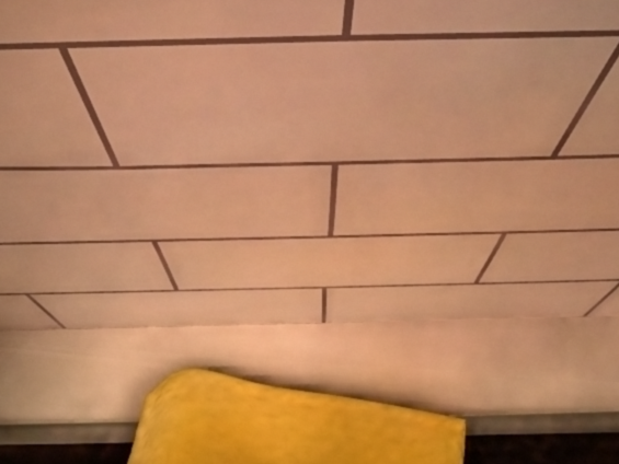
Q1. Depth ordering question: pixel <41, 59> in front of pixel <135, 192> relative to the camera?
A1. Yes

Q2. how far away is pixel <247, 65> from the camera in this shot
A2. It's 0.116 meters away.

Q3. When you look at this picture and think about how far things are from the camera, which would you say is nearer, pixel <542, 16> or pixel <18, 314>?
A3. Pixel <542, 16> sits closer.

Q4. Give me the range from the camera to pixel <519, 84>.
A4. Depth: 0.124 meters.

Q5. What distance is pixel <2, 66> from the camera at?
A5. 0.114 meters, roughly.

